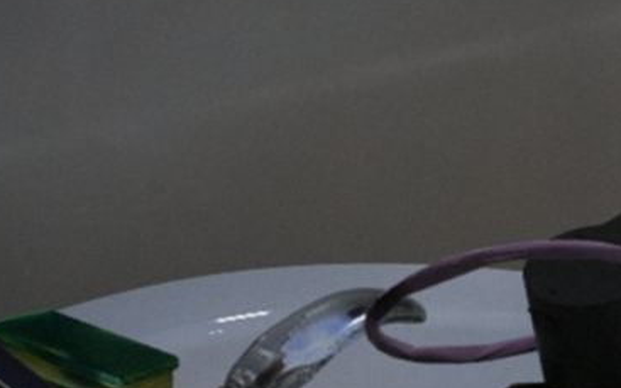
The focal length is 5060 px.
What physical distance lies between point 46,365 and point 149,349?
0.055 m

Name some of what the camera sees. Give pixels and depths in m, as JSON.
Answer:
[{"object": "chrome tap", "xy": [307, 329], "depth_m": 2.530}]

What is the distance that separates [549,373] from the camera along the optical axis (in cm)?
200.0

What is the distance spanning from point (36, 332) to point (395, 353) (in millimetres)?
689

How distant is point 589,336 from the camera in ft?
6.475

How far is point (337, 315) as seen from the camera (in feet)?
8.309

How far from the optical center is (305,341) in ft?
8.283

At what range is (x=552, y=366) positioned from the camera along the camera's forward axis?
6.543 feet

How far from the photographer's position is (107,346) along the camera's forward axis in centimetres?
269.9

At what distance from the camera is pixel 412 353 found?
6.757ft

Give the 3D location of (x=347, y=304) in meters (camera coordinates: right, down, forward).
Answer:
(0.019, 0.055, 2.539)

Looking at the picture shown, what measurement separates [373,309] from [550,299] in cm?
7.3

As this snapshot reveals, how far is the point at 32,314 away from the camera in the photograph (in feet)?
8.975

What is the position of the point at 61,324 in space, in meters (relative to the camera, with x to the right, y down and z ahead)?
(-0.134, 0.070, 2.724)
